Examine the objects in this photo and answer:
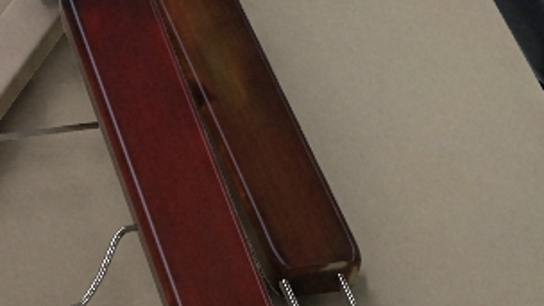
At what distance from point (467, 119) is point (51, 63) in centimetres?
13.4

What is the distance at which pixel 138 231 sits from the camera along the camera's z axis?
0.850 meters

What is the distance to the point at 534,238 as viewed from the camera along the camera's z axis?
0.901m

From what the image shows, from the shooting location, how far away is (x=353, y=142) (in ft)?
3.047

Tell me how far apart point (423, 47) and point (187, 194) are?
0.145 m

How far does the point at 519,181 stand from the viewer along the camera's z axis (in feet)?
3.021

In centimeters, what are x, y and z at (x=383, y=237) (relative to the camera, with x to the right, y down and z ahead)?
(3.4, 2.5, 89.6)

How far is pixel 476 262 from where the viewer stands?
891 millimetres

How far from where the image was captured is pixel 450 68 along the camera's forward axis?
3.150ft

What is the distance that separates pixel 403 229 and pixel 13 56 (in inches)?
5.28

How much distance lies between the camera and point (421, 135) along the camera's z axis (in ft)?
3.064

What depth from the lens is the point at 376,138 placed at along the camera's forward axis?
93.1 centimetres

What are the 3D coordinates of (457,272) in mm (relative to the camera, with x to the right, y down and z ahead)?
(55, 36, 887)

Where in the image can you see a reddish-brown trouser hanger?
(151,167)

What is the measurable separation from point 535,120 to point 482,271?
2.94 inches
